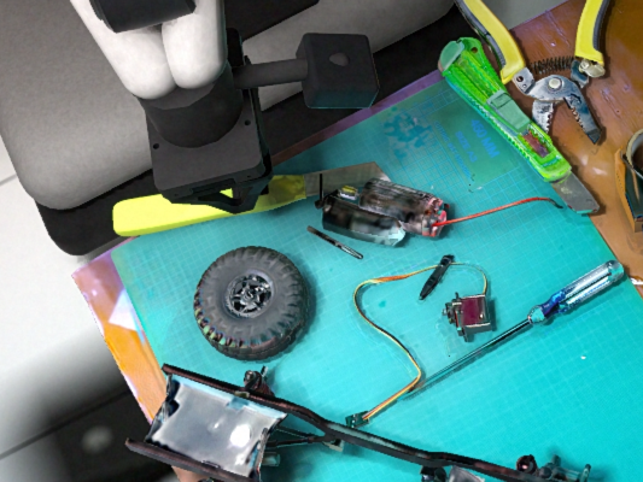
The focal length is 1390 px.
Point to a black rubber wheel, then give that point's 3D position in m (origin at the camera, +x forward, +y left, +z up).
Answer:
[252,321], at (0.903, 0.045, -0.052)

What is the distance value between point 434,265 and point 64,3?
0.620 metres

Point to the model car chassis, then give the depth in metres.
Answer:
[218, 439], 0.838 metres

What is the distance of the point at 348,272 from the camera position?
936 millimetres

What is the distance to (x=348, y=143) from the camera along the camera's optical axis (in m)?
0.980

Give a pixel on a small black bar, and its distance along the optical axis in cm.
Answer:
[425,292], 91.4 cm

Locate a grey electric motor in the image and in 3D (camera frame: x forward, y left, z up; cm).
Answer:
(374,215), at (92.3, -3.5, 1.7)

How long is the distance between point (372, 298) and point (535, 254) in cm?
11.2

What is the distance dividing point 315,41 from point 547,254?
21.9 cm

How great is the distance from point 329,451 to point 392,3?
56.8 cm

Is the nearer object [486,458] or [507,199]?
[486,458]

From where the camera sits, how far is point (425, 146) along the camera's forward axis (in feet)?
3.169

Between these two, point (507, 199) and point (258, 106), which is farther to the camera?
point (507, 199)

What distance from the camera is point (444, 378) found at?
890 mm

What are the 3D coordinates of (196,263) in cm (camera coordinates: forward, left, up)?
(96.3, 8.7, -1.6)

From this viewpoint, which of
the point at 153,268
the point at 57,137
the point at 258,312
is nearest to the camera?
the point at 258,312

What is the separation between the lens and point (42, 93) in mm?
1339

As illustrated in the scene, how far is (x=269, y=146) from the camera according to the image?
4.583 feet

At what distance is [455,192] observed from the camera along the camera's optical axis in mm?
946

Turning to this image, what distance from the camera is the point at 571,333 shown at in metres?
0.886

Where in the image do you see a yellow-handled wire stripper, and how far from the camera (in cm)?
(491, 25), 98.6 cm

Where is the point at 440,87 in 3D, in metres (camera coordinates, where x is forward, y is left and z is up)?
(0.984, -0.085, 0.109)
